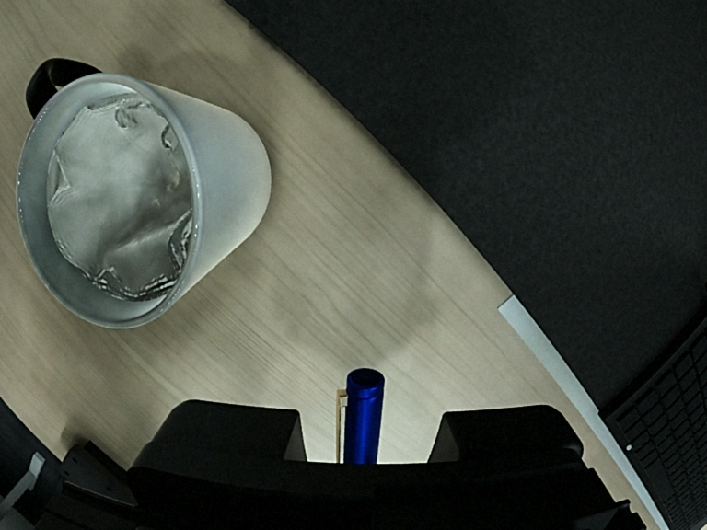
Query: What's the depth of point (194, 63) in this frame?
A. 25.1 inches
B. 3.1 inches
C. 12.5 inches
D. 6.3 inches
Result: D
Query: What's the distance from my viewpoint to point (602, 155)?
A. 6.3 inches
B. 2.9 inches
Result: A
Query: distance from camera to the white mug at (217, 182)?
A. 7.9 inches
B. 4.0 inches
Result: B
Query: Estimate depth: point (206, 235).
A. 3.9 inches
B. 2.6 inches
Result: A
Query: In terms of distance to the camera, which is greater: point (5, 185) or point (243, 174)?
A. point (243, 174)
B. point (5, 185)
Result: B
